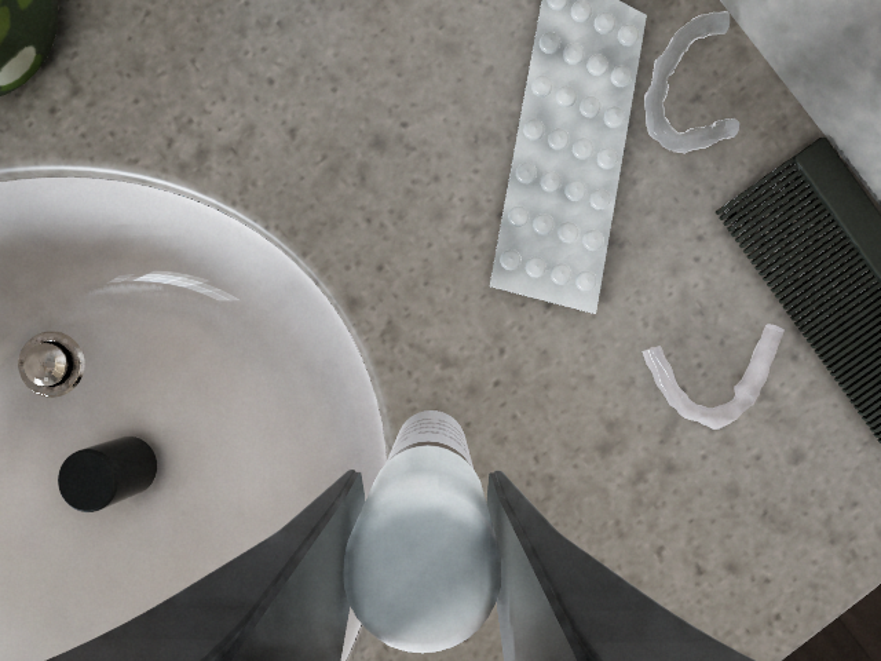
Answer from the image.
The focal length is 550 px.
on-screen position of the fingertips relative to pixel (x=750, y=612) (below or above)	above
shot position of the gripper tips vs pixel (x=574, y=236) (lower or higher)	lower
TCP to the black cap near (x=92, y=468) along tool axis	13.5cm
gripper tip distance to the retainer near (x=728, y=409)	18.6cm
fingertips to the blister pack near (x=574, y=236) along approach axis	14.8cm
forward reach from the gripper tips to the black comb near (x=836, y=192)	16.2cm
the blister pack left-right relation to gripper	right
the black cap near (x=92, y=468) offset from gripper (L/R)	22.0cm left
